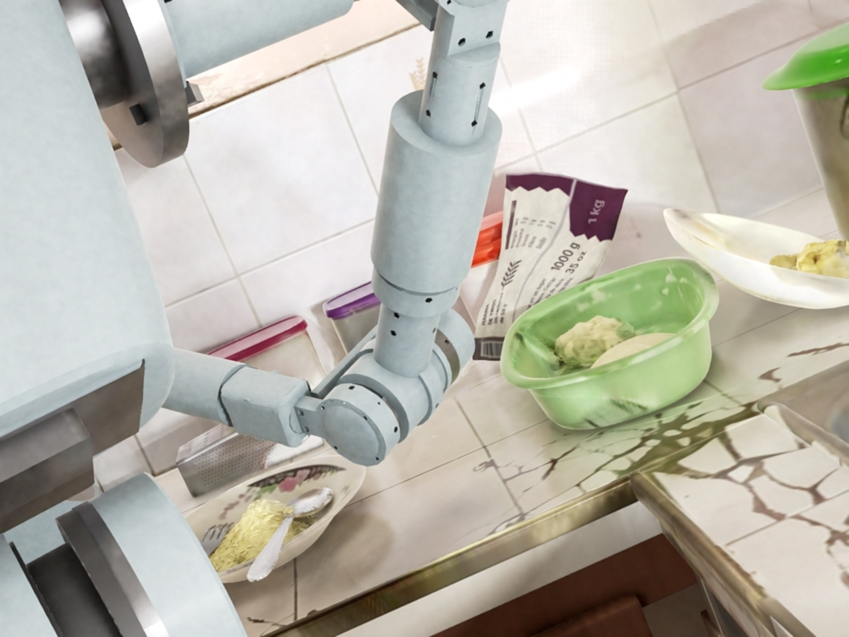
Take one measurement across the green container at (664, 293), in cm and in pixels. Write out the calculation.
Actual size: about 19.2 cm
Opposite edges: (510, 384), (714, 313)
Size in pixels = sqrt((714 - 510)^2 + (384 - 313)^2) = 216 px
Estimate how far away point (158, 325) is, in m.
0.502
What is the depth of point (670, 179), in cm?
151.2
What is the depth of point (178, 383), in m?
0.963
